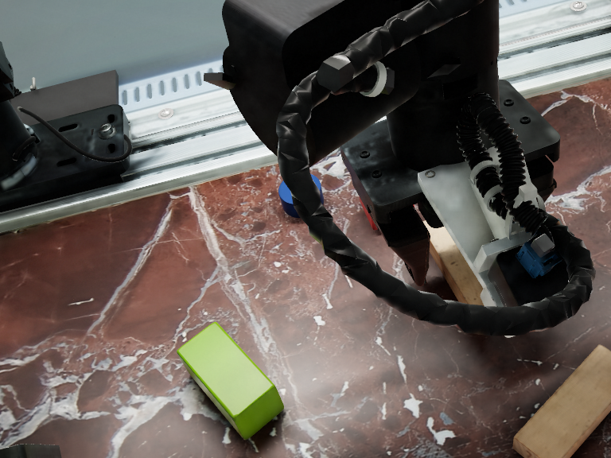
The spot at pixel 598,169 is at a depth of 20 in.
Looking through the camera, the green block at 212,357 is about 17 in away.
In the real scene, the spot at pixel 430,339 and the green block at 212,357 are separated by 5 in, point to point.
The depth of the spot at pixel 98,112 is 24 in.
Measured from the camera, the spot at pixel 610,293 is 17 in away.
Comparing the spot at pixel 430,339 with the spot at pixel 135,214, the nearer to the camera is the spot at pixel 430,339.
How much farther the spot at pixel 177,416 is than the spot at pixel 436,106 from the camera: 4 in.
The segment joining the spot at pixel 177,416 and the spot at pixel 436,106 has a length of 9 in.
